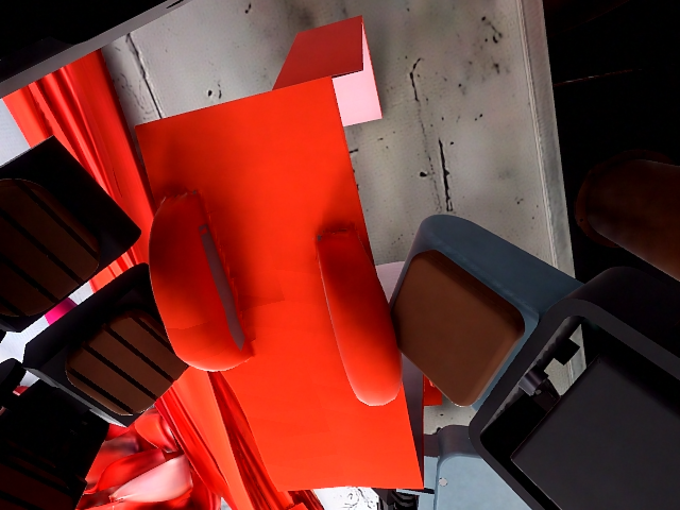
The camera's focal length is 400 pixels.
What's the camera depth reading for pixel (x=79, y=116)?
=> 11.7 inches
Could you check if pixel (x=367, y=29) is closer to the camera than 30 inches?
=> yes
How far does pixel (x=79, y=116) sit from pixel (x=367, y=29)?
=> 8.6 inches
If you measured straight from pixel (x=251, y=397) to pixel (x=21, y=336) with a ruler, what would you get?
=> 17.1 inches
